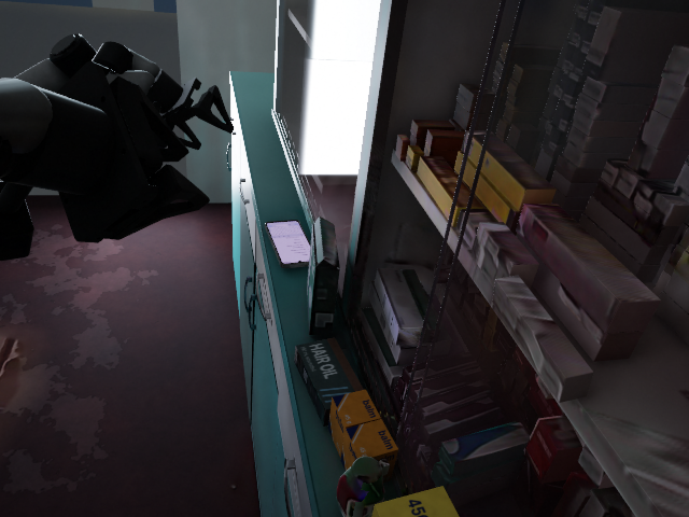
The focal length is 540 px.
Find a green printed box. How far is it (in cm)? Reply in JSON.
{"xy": [326, 265], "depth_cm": 83.5}
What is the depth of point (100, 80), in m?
0.34
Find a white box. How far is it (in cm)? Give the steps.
Position in the image: (401, 299)
Edges: (384, 311), (414, 300)
Size in the image = sqrt((414 - 384)^2 + (311 - 300)^2) = 32 px
Physical size ≈ 4.7 cm
Depth = focal length * physical size / size in the image = 540 * 4.7 / 32 = 79.3 cm
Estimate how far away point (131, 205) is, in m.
0.33
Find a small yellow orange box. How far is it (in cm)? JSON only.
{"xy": [343, 409], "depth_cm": 69.7}
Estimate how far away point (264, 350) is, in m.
1.29
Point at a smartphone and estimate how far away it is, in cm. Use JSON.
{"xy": [298, 250], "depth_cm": 109.0}
